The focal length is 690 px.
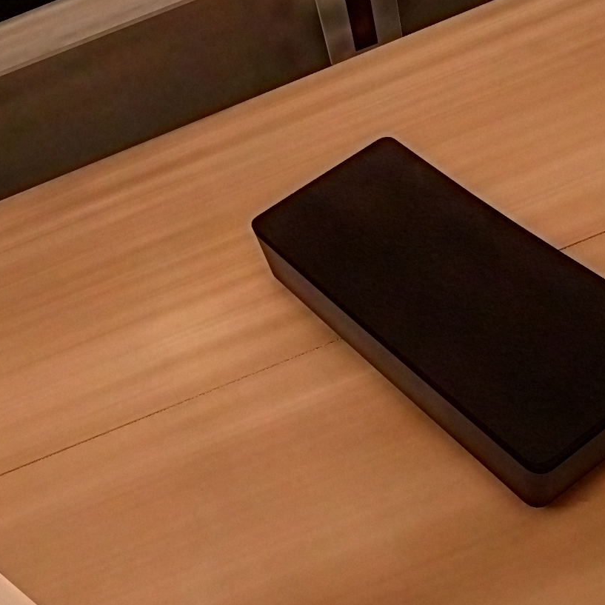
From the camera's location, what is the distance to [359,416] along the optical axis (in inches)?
8.05

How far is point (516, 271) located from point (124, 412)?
13.1 centimetres

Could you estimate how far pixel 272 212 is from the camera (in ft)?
0.740

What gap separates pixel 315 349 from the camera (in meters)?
0.222

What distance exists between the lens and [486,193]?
245mm

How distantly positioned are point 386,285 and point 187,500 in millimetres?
86

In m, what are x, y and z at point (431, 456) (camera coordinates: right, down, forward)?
(0.036, 0.043, 0.192)

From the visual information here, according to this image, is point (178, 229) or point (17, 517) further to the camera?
point (178, 229)

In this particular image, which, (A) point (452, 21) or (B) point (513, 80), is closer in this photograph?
(B) point (513, 80)

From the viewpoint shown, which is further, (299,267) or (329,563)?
(299,267)

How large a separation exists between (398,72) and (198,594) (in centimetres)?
22.2

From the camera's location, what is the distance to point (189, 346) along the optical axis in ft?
0.775

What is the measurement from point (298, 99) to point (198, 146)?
49 mm

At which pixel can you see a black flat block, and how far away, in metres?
(455, 318), 0.184 metres

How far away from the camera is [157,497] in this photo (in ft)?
0.671

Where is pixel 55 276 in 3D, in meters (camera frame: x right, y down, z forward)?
(-0.099, -0.010, 0.274)

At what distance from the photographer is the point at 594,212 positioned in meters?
0.228

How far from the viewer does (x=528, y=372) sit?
0.556 ft
